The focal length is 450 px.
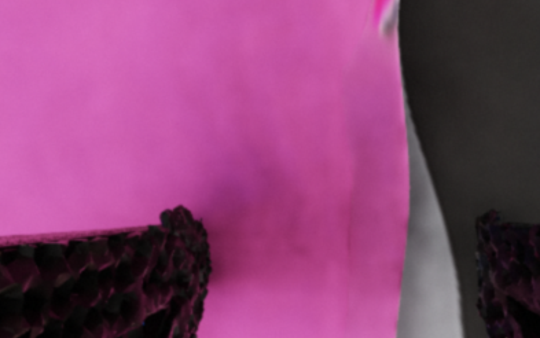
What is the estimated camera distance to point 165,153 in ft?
0.30

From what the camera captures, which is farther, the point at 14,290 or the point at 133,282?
the point at 133,282

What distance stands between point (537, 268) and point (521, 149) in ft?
0.13

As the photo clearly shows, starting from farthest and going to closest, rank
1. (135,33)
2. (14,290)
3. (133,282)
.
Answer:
1. (135,33)
2. (133,282)
3. (14,290)

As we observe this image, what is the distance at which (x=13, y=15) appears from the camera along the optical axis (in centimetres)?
9.2

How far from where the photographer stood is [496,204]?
0.318 ft

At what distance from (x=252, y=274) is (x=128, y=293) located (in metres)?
0.04

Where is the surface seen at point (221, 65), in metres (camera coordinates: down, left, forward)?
(-0.019, 0.008, 0.083)

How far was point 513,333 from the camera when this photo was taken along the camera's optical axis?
0.08 meters

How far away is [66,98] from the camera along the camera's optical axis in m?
0.10

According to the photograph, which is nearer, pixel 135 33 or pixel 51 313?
pixel 51 313

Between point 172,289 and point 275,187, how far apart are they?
26 mm

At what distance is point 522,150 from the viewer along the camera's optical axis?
94 mm

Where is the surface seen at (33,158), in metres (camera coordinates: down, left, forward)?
(-0.003, 0.051, 0.105)

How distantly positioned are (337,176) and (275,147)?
1.3 cm

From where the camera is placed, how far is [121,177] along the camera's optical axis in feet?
0.33

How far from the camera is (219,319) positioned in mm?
102

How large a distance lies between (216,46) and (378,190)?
0.134 feet

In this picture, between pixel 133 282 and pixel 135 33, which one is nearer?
pixel 133 282

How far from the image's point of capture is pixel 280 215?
90 millimetres

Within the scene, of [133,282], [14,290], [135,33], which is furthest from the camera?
[135,33]

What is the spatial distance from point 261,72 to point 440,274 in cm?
6.4

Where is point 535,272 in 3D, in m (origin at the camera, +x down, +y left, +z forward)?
(0.016, -0.041, 0.065)
